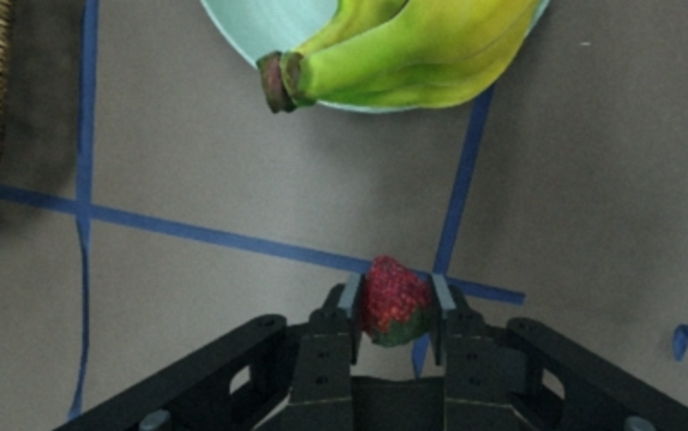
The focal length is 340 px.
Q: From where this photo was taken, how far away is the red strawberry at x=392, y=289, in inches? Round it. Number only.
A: 5
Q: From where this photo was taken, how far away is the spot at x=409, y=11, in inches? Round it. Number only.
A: 4
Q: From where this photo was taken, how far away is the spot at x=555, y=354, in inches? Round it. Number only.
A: 3
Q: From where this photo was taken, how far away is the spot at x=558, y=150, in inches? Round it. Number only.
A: 8
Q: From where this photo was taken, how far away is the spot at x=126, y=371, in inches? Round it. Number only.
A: 11
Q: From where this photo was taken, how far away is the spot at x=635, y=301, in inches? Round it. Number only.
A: 8
